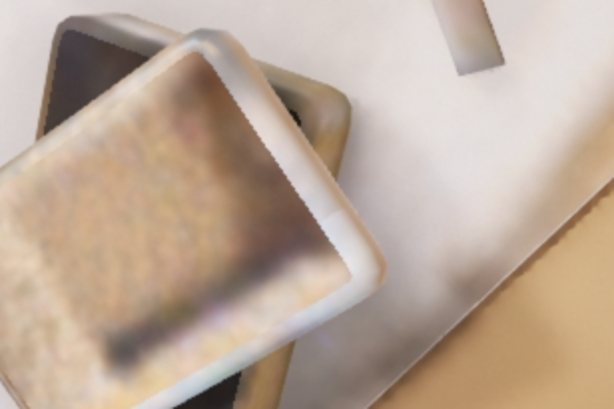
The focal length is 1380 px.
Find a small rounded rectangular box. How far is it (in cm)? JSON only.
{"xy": [132, 296], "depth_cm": 25.9}
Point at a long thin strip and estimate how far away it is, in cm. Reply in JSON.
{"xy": [465, 50], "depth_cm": 25.3}
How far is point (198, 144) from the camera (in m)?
0.246
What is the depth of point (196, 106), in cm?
24.4
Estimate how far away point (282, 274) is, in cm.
24.6
